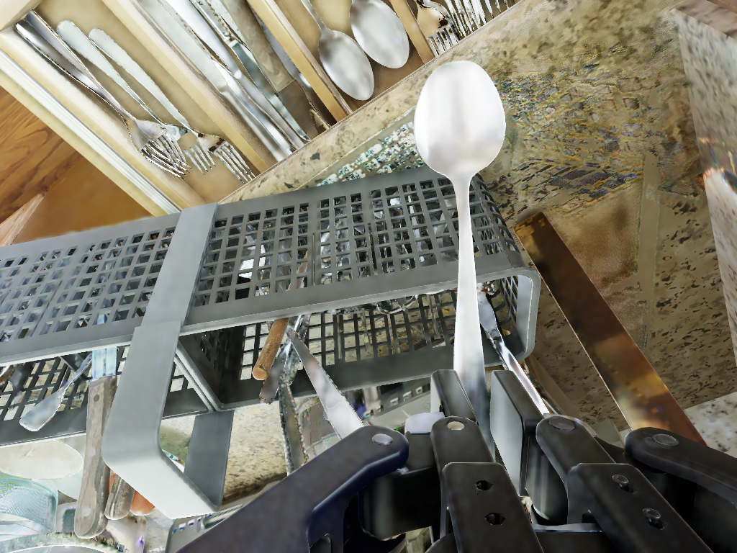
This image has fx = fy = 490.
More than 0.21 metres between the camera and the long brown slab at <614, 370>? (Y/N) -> Y
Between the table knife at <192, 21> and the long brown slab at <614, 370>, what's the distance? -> ~0.427 metres
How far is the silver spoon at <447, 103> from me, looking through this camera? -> ~0.197 metres
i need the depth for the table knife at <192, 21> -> ~0.418 metres
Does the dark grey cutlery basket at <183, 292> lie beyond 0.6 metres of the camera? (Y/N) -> N
